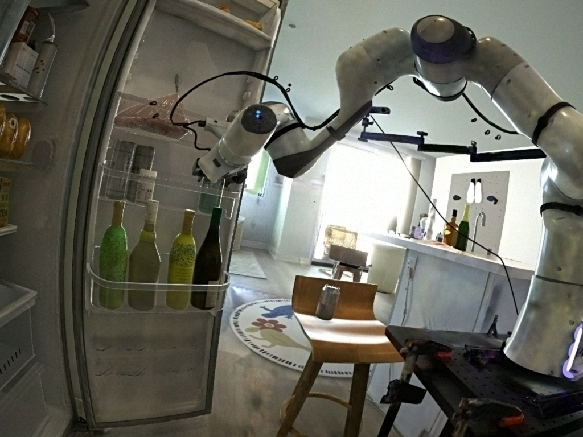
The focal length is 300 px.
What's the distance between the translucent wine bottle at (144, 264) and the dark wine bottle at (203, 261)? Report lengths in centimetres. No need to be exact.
About 16 centimetres
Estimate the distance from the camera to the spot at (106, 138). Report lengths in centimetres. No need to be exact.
About 60 centimetres
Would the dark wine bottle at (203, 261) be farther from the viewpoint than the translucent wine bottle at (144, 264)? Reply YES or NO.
YES
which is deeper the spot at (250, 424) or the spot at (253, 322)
The spot at (253, 322)
